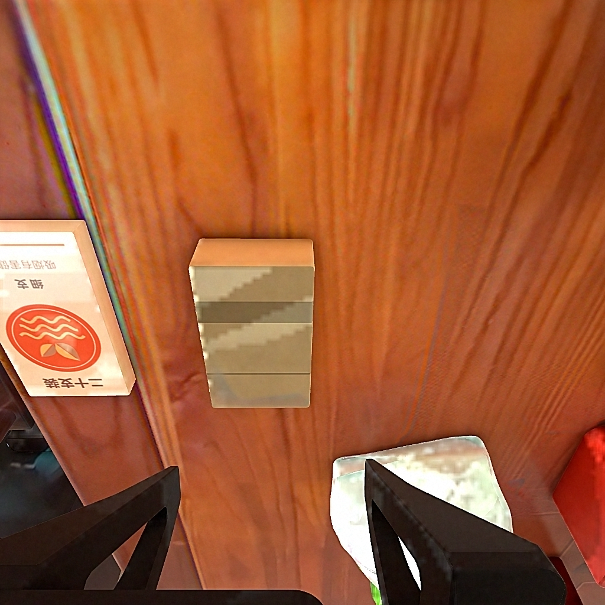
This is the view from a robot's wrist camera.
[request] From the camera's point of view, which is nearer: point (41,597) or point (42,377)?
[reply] I'd say point (41,597).
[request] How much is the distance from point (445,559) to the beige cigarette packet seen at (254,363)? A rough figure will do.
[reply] They're about 14 cm apart.
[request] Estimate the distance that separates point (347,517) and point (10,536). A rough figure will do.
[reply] 21 cm or so.
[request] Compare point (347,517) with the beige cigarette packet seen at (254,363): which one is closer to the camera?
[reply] Looks like the beige cigarette packet seen at (254,363).
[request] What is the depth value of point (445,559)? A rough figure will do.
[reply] Approximately 7 cm.
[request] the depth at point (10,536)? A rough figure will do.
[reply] Point (10,536) sits about 9 cm away.
